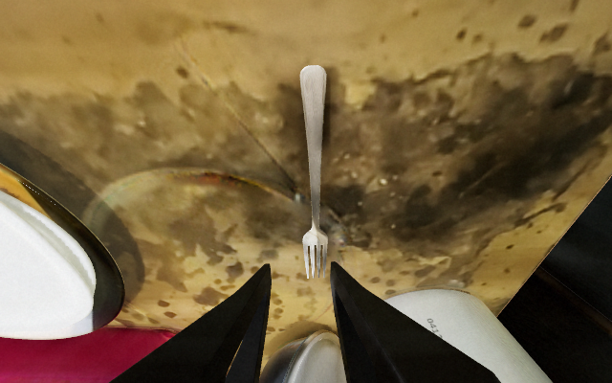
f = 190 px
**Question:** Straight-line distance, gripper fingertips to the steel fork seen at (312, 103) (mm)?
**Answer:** roughly 106 millimetres

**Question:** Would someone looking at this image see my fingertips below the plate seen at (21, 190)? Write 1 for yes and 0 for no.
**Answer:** 1.

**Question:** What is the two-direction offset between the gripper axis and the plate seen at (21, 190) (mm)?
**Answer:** Shift 189 millimetres to the left and 38 millimetres up.

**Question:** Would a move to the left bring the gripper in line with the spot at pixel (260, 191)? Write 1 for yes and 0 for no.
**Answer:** 1

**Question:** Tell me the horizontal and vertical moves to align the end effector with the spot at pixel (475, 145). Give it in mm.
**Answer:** 137 millimetres to the right and 65 millimetres up should do it.

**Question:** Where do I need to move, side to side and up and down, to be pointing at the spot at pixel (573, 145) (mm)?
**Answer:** I'd say 214 millimetres to the right and 64 millimetres up.

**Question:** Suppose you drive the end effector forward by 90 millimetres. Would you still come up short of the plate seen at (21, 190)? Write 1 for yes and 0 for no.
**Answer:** 0

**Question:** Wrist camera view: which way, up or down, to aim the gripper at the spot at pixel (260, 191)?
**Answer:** Shift up.

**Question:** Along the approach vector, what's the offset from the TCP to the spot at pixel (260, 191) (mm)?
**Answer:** Approx. 68 millimetres.

